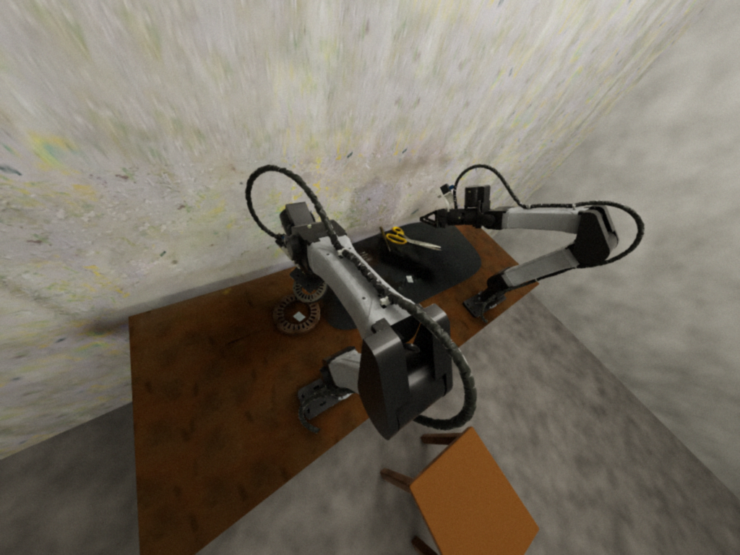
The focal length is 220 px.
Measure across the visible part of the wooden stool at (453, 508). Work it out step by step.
Actual size ~ 32.5 cm
Edges: (427, 529), (502, 472)
Apparent size = sqrt((502 - 427)**2 + (529 - 472)**2) = 94 px
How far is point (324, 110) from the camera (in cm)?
49.3
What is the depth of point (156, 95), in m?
0.348
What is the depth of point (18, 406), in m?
0.677
